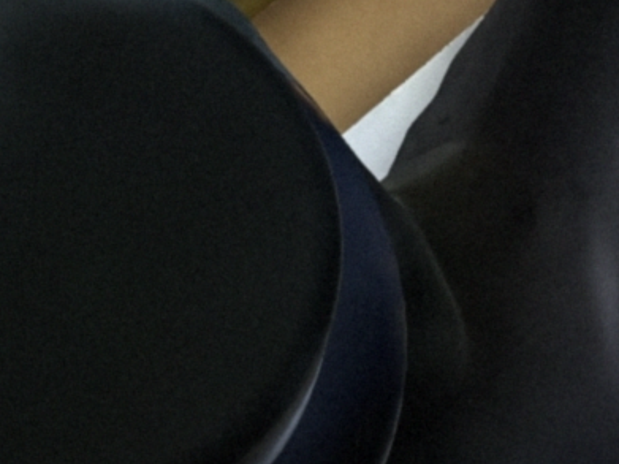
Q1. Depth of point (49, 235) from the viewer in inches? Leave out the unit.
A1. 18.9

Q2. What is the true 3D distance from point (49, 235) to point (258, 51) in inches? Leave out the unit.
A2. 1.3

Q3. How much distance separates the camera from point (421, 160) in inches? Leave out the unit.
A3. 26.1

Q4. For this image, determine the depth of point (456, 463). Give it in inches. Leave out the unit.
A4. 25.3

